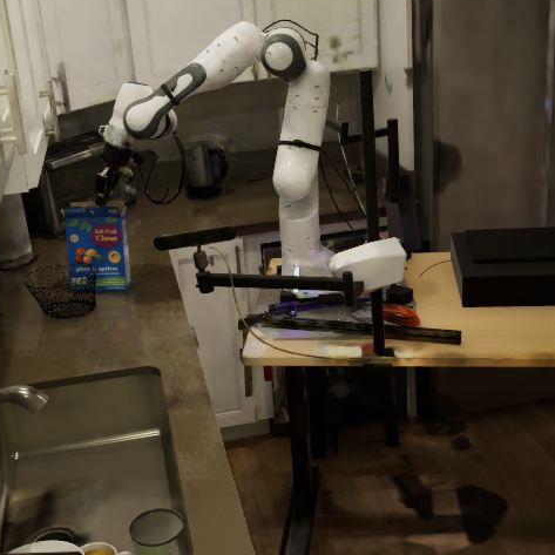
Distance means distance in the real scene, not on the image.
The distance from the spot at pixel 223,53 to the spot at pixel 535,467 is 188 cm.
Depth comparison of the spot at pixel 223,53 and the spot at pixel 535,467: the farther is the spot at pixel 535,467.
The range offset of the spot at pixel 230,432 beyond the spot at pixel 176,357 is 131 cm.
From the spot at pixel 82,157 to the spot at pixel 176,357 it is 117 cm.
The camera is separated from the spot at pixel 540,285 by 224 cm.
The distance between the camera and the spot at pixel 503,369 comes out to 326 cm.
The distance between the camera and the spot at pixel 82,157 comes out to 290 cm.
